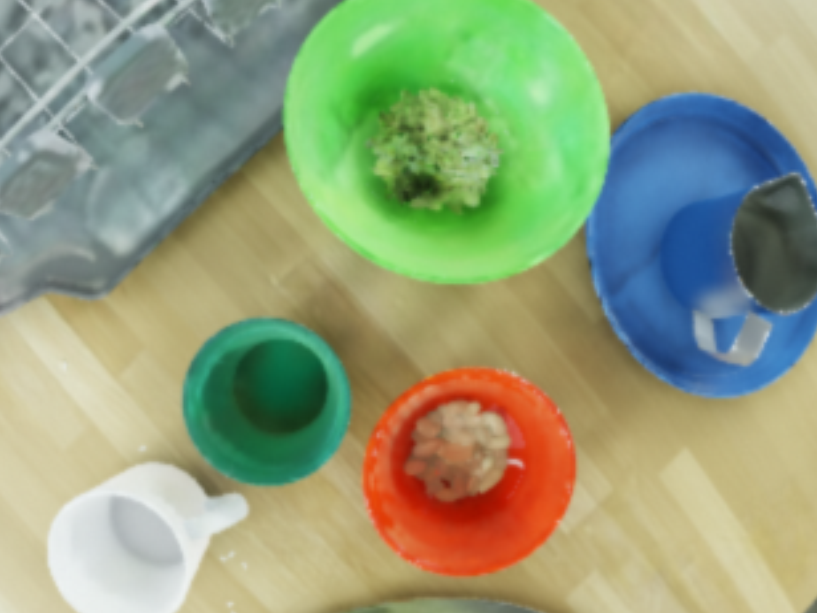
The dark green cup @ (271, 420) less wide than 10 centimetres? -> yes
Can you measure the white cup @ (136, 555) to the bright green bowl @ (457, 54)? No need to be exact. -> approx. 35 centimetres
